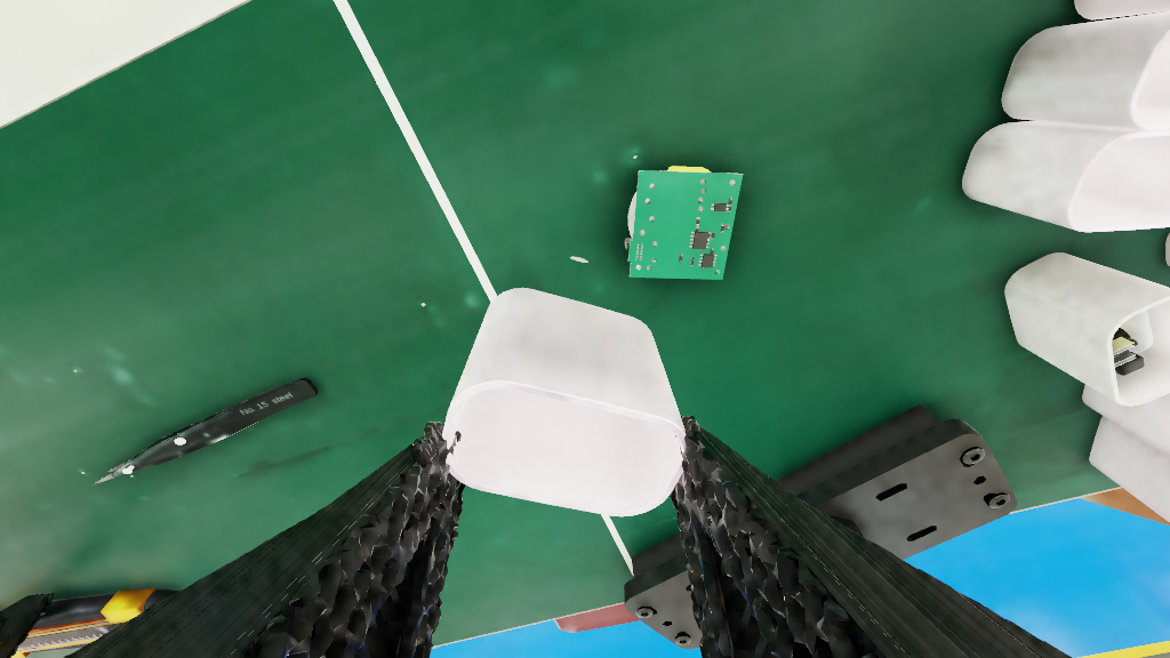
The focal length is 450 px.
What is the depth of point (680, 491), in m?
0.091
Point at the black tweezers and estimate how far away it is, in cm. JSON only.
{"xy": [272, 401], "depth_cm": 20.9}
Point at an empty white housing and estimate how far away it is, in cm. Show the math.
Pixel: (549, 376)
Edge pixels: (460, 378), (685, 434)
Span in the image = √((685 - 460)² + (434 - 378)²) = 232 px
Actual span ≈ 4.3 cm
Distance from the camera = focal length × actual span / span in the image = 450 × 4.3 / 232 = 8.3 cm
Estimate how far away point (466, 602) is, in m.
0.294
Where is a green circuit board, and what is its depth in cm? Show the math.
Pixel: (683, 219)
Edge pixels: (675, 278), (689, 166)
Span in the image = √((689 - 675)² + (278 - 166)²) = 113 px
Actual span ≈ 3.9 cm
Distance from the camera = focal length × actual span / span in the image = 450 × 3.9 / 113 = 15.5 cm
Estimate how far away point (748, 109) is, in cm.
15.7
